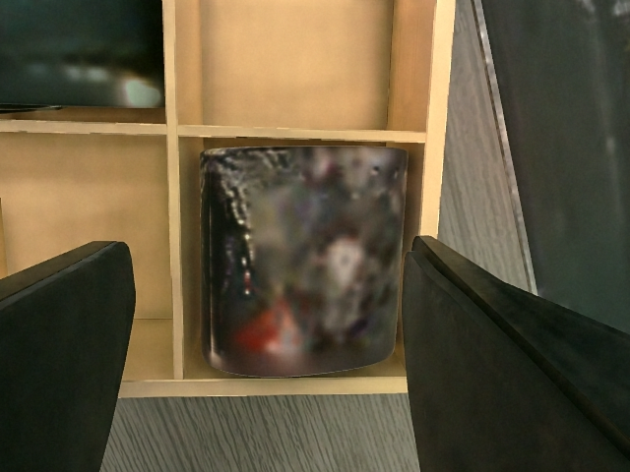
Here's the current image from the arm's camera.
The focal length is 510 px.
Tell me the distance from the camera to pixel 416,386. A rough figure will do.
around 3 inches
Is it pixel 242,451 or pixel 7,125 that's farther from the camera?
pixel 242,451
Give the depth of pixel 315,33 relative to the camera. A rough figure will do.
around 7 inches
Can you see whether pixel 177,371 or pixel 150,185 is farther from the camera?
pixel 150,185
How much is the distance from pixel 458,350 to pixel 7,125? A rough figure will do.
around 5 inches
